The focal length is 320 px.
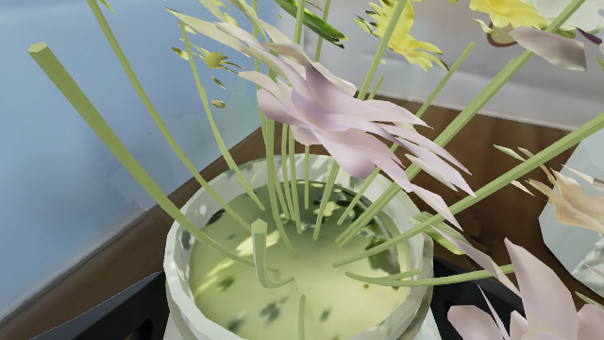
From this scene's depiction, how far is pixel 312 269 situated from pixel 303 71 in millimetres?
78

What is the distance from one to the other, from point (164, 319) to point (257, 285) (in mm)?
38

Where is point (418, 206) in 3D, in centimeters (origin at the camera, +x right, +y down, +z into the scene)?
(8.3, 2.6, 22.6)

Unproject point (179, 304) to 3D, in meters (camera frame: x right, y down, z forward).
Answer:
(-0.031, 0.034, 0.080)

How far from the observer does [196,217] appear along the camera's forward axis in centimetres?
11.3

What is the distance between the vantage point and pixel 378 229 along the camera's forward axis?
0.110 m

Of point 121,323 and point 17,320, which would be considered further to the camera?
point 17,320

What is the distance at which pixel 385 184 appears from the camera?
119 mm

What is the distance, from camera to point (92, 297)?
17.1cm

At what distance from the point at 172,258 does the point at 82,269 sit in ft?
0.444

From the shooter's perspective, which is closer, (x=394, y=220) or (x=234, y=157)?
(x=394, y=220)

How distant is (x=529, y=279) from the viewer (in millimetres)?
18

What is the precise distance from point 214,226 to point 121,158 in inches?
3.17

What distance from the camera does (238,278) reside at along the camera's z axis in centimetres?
9.4

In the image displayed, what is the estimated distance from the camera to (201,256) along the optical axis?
10.3 cm

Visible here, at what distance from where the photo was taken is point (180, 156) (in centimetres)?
8.1

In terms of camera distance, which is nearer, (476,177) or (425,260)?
(425,260)

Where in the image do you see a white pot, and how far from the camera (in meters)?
(232, 240), 0.106 meters
